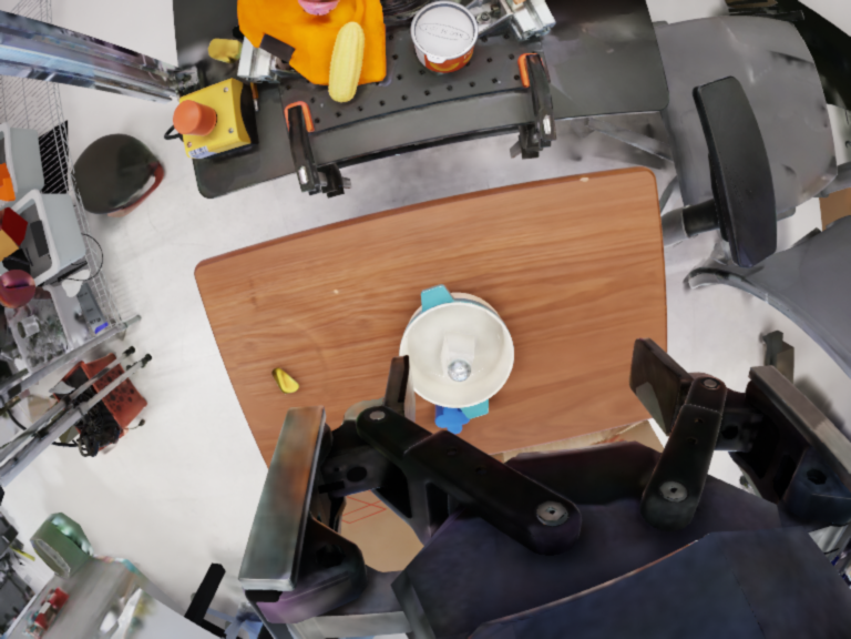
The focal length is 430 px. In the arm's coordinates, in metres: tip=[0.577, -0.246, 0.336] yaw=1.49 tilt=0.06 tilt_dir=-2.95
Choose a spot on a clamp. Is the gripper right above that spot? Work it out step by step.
Clamp: at (532, 134)
Going straight down, the gripper lands at: (470, 244)
Offset right in the picture: about 0.082 m
Offset up in the picture: about 0.125 m
Picture right, in the arm's axes = (cos(yaw), sin(yaw)) = (cos(1.49), sin(1.49)) = (0.081, 0.997)
Picture up, in the arm's axes = (-sin(yaw), cos(yaw)) = (-0.997, 0.081)
Move = offset right * picture right + offset up * picture up = 0.082 * (0.081, 0.997) + 0.125 * (-0.997, 0.081) = (-0.118, 0.092) m
New position = tip + move = (0.577, -0.246) + (-0.118, 0.092) = (0.459, -0.154) m
Length of the move = sqrt((-0.118)^2 + 0.092^2) = 0.150 m
Lined up (within 0.02 m)? 0.150 >= 0.02, so no
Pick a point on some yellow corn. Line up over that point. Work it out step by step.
Yellow corn: at (341, 85)
Going straight down, the gripper lands at: (470, 244)
Offset right in the picture: about -0.122 m
Offset up in the picture: about 0.187 m
Picture right, in the arm's axes = (cos(yaw), sin(yaw)) = (cos(1.49), sin(1.49)) = (0.081, 0.997)
Picture up, in the arm's axes = (-sin(yaw), cos(yaw)) = (-0.997, 0.081)
Move = offset right * picture right + offset up * picture up = -0.122 * (0.081, 0.997) + 0.187 * (-0.997, 0.081) = (-0.196, -0.106) m
New position = tip + move = (0.577, -0.246) + (-0.196, -0.106) = (0.381, -0.352) m
Length of the move = sqrt((-0.196)^2 + (-0.106)^2) = 0.223 m
Already lined up (within 0.02 m)? 0.223 >= 0.02, so no
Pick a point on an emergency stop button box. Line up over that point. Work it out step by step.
Emergency stop button box: at (206, 115)
Going straight down, the gripper lands at: (470, 244)
Offset right in the picture: about -0.262 m
Offset up in the picture: about 0.175 m
Picture right, in the arm's axes = (cos(yaw), sin(yaw)) = (cos(1.49), sin(1.49)) = (0.081, 0.997)
Picture up, in the arm's axes = (-sin(yaw), cos(yaw)) = (-0.997, 0.081)
Move = offset right * picture right + offset up * picture up = -0.262 * (0.081, 0.997) + 0.175 * (-0.997, 0.081) = (-0.196, -0.247) m
New position = tip + move = (0.577, -0.246) + (-0.196, -0.247) = (0.381, -0.493) m
Length of the move = sqrt((-0.196)^2 + (-0.247)^2) = 0.315 m
Already lined up (within 0.02 m)? 0.315 >= 0.02, so no
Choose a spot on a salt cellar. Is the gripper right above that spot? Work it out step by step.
Salt cellar: at (461, 356)
Going straight down, the gripper lands at: (470, 244)
Offset right in the picture: about -0.019 m
Offset up in the picture: about -0.112 m
Picture right, in the arm's axes = (cos(yaw), sin(yaw)) = (cos(1.49), sin(1.49)) = (0.081, 0.997)
Picture up, in the arm's axes = (-sin(yaw), cos(yaw)) = (-0.997, 0.081)
Move = offset right * picture right + offset up * picture up = -0.019 * (0.081, 0.997) + (-0.112) * (-0.997, 0.081) = (0.110, -0.028) m
New position = tip + move = (0.577, -0.246) + (0.110, -0.028) = (0.687, -0.274) m
Length of the move = sqrt(0.110^2 + (-0.028)^2) = 0.114 m
Lined up (within 0.02 m)? 0.114 >= 0.02, so no
